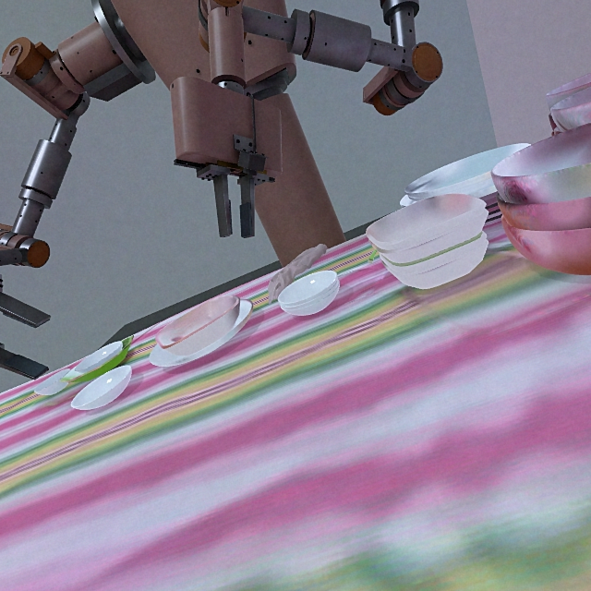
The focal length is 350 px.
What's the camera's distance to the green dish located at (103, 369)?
The green dish located at (103, 369) sits about 533 millimeters away.

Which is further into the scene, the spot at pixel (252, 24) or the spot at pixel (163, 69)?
The spot at pixel (163, 69) is deeper.

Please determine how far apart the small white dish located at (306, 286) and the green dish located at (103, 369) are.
Straight line: 343 millimeters.

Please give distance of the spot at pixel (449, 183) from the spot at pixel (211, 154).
Around 338 millimeters, point to point.

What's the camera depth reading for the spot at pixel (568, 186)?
The camera is 219 millimeters from the spot at pixel (568, 186).

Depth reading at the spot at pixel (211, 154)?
Somewhere near 399 millimeters.

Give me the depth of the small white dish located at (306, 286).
Around 453 millimeters.

